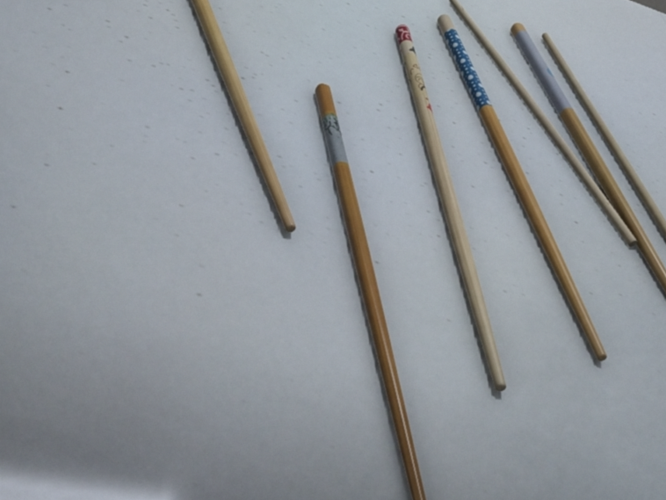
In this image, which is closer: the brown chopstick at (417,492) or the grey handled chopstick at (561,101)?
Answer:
The brown chopstick.
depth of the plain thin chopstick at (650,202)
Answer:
23 inches.
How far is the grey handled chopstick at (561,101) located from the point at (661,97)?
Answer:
5 inches.
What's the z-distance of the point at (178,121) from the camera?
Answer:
18 inches.
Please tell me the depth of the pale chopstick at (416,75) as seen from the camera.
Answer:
22 inches.
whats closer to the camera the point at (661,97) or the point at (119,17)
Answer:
The point at (119,17).
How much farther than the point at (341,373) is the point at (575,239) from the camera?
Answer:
5 inches.
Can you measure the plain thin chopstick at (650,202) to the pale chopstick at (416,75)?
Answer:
6 inches.
